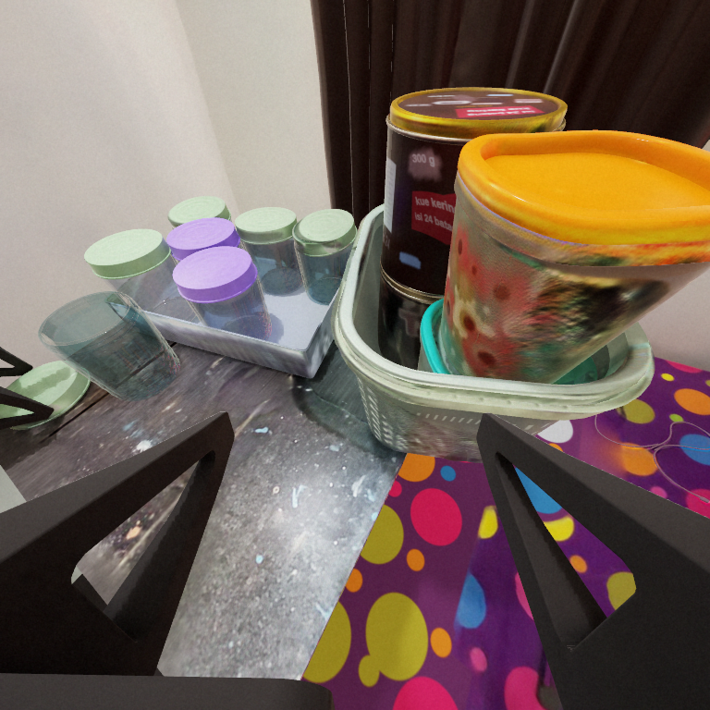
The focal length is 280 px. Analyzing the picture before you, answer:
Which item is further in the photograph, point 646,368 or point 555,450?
point 646,368

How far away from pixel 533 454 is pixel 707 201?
0.147 metres

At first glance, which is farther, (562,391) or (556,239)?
(562,391)

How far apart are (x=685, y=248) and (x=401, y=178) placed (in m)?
0.176

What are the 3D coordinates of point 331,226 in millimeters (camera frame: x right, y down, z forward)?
(-34, -186, 398)

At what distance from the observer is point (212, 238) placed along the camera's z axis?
381 mm

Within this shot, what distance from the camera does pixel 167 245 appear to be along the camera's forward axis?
1.274 ft

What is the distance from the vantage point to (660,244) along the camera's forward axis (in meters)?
0.100

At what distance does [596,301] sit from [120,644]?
0.198 meters

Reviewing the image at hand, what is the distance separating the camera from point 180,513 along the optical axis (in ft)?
0.290

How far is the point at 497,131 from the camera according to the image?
0.565 feet

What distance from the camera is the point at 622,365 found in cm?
16.8

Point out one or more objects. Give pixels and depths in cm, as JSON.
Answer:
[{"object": "floral box", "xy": [514, 274], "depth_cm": 12.6}, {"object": "green lid", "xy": [104, 262], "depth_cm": 34.0}, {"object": "purple lid", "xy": [204, 277], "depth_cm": 32.3}, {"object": "jar", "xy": [109, 349], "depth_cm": 29.4}]

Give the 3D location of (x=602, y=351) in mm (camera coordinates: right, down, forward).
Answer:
(185, -2, 207)

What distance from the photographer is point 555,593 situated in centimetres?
7.5

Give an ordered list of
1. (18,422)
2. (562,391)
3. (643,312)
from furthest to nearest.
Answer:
(18,422) → (562,391) → (643,312)

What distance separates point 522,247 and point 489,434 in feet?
0.253

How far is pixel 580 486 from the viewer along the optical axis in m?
0.062
